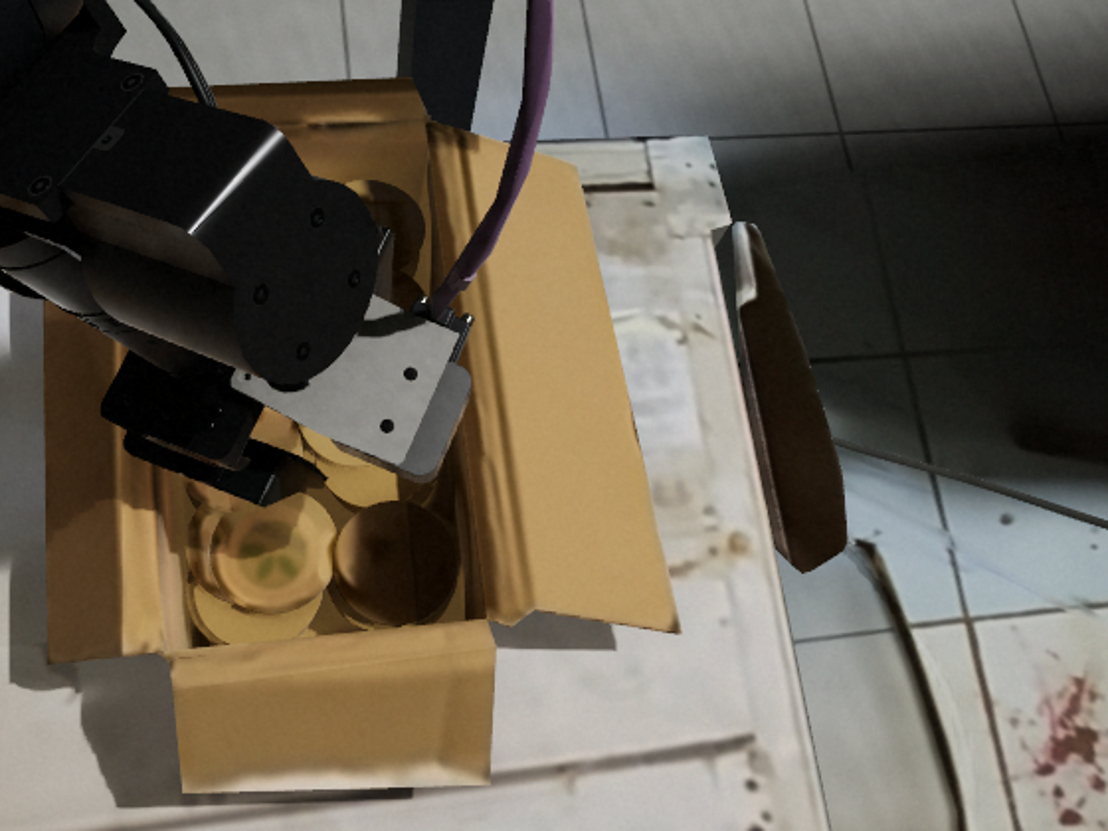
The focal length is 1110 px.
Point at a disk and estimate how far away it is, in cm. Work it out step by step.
Position in the image: (200, 549)
Endpoints: (202, 502), (212, 595)
Apparent size = √((212 − 202)² + (595 − 502)²) = 94 px
Actual size ≈ 4.1 cm
Distance from the camera = focal length × actual size / apparent size = 1110 × 4.1 / 94 = 48.4 cm
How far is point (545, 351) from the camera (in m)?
0.50
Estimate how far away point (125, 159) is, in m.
0.28
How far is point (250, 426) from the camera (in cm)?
39.3
